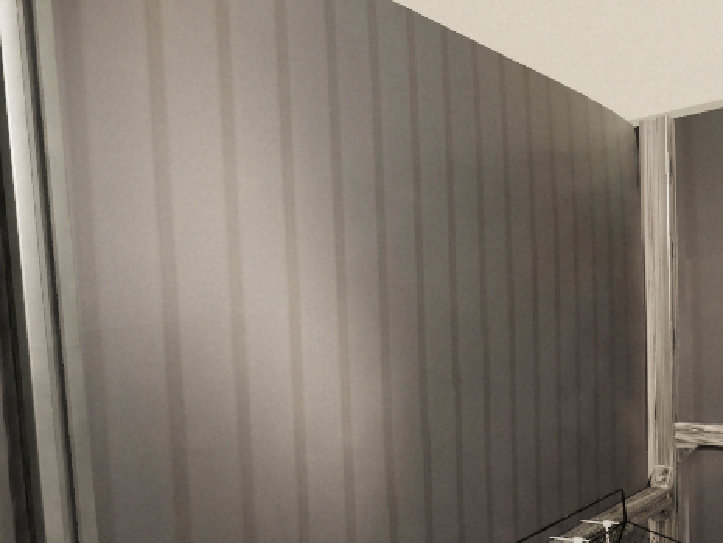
Query: Say the depth of the spot at pixel (664, 249).
Result: 114.8 cm.
Query: For this image, determine the depth of the spot at pixel (555, 453).
Result: 89.1 cm.
Query: Let me know the depth of the spot at pixel (597, 271).
Result: 101.1 cm.
Query: What distance is the spot at pixel (97, 28) from the camera at?
Result: 44.6 cm.
